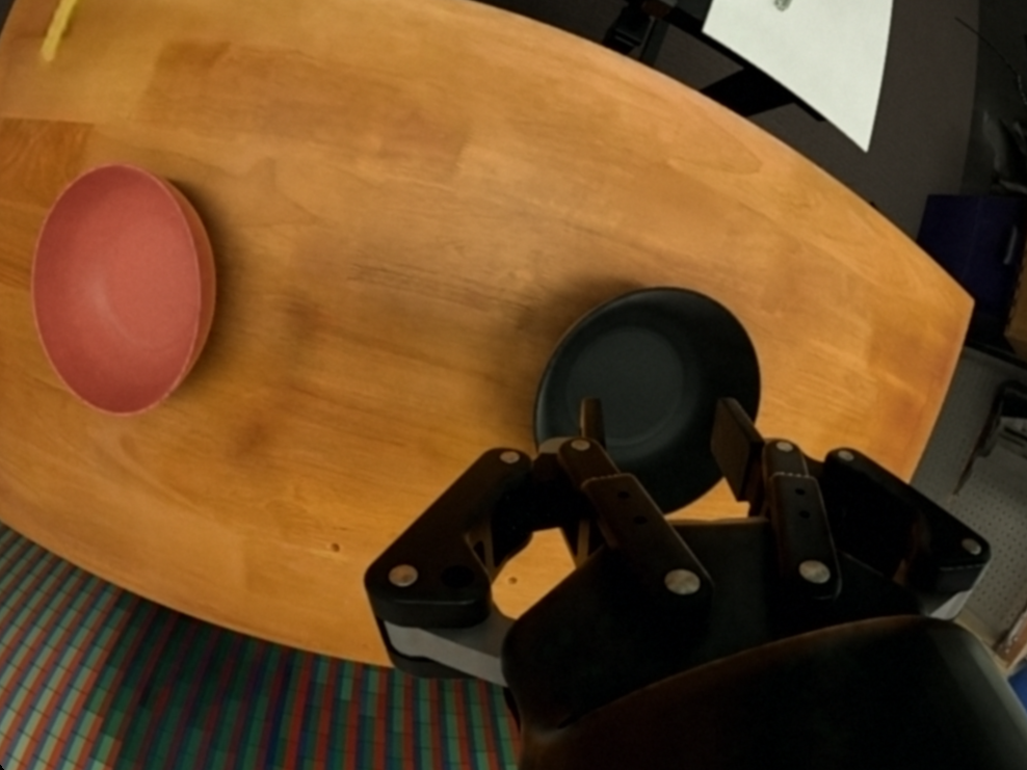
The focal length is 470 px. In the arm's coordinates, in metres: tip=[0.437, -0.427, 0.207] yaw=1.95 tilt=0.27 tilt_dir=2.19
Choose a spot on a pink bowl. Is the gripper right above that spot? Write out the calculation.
Pink bowl: pixel (121, 264)
Where the gripper would land: (565, 339)
Error right in the picture ≈ -0.342 m
Error up in the picture ≈ 0.068 m
Picture right, in the arm's axes = (cos(yaw), sin(yaw)) = (cos(1.95), sin(1.95)) = (-0.370, 0.929)
Picture up, in the arm's axes = (-sin(yaw), cos(yaw)) = (-0.929, -0.370)
Move = error right × picture right + error up × picture up = -0.342 × (-0.370, 0.929) + 0.068 × (-0.929, -0.370) = (0.063, -0.343) m
Goal = tip + move = (0.437, -0.427) + (0.063, -0.343) = (0.500, -0.770) m
Length of the move = √(0.063² + (-0.343)²) = 0.349 m
Lined up (within 0.02 m)? 0.349 ≥ 0.02, so no
